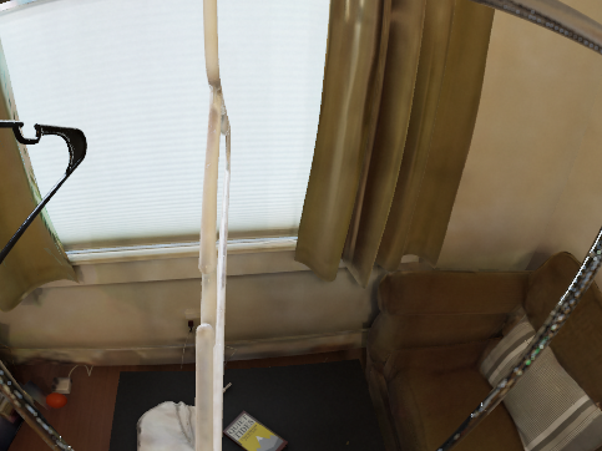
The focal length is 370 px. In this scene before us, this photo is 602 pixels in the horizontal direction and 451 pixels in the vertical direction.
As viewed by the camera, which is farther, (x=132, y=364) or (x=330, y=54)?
(x=132, y=364)

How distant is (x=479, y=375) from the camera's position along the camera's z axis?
52.36 inches

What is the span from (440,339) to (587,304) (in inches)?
25.76

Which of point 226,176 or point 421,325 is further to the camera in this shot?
point 421,325

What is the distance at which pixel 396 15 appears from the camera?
873mm

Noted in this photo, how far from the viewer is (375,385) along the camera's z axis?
4.797ft

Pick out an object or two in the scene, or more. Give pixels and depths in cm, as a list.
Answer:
- yellow book [252, 430]: 104.6 cm
- curtain [378, 122]: 106.2 cm

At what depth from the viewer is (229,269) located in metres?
1.42

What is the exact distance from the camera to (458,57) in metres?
1.04

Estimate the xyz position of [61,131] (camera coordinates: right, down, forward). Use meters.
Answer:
(-0.251, -0.109, 0.334)

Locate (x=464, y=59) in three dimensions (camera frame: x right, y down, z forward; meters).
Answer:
(0.530, -0.530, 1.040)

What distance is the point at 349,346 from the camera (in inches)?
75.66

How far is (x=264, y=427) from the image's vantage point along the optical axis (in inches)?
41.70

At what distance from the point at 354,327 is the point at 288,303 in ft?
1.41

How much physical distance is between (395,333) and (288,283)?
1.648 feet

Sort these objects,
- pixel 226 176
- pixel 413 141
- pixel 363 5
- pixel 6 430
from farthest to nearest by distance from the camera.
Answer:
pixel 6 430, pixel 413 141, pixel 363 5, pixel 226 176

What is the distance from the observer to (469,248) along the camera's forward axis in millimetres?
1715

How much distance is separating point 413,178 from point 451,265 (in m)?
0.79
